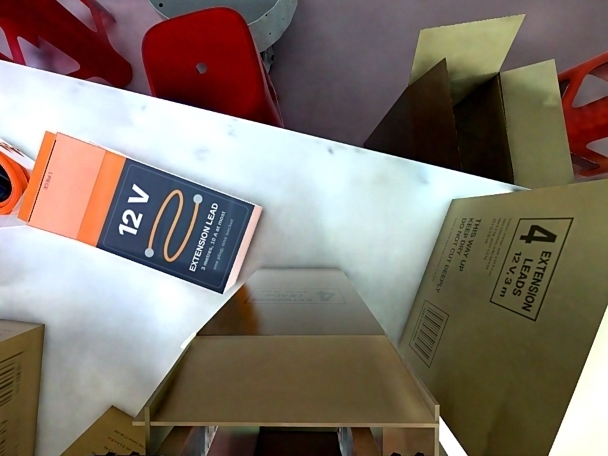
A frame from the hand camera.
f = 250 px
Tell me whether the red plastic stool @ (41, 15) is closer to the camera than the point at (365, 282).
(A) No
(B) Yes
(A)
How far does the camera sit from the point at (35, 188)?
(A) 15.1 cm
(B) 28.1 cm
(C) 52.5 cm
(B)
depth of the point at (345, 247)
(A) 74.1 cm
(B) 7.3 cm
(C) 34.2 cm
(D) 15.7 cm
(C)
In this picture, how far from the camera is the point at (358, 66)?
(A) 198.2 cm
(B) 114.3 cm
(B)
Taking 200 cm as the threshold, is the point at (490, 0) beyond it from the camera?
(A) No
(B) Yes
(A)
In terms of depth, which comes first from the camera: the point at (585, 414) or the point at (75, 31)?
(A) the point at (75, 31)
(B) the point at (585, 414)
(B)
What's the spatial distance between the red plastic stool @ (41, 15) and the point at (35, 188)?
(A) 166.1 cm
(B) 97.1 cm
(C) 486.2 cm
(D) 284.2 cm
(B)
